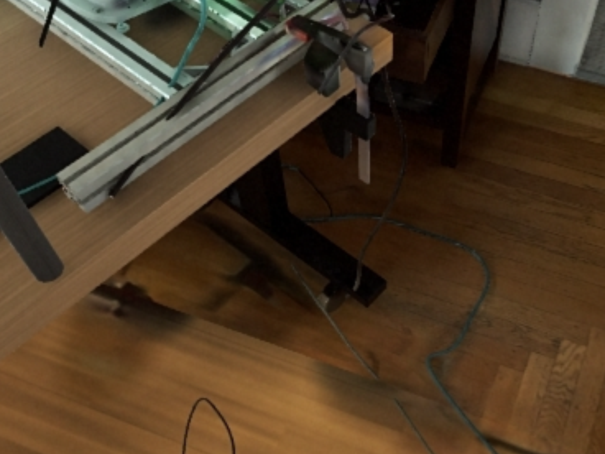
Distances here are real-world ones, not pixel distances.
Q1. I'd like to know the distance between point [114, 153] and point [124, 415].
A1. about 0.79 m

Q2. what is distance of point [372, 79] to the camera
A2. about 1.77 m

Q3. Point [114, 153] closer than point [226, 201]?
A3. yes

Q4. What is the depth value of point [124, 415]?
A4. about 1.47 m

